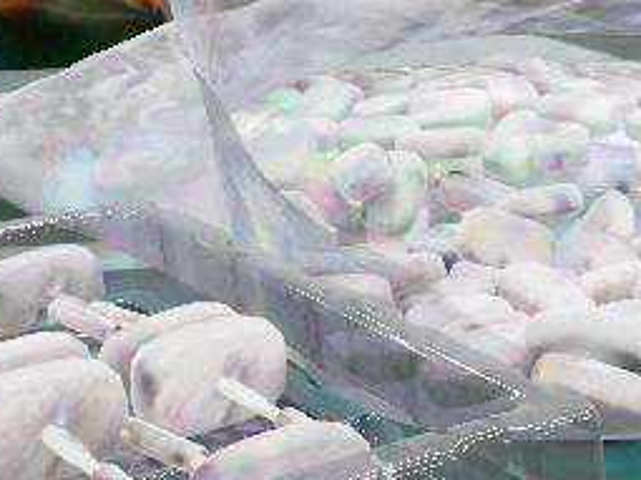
Q: Quick sanity check: point [476, 81] more than 28 cm out from the camera?
A: yes
Q: Depth to point [436, 149], please.
A: approx. 51.1 cm
Q: Roughly how far is point [476, 81] from point [28, 420] in the actual scene?
A: approx. 35.2 cm
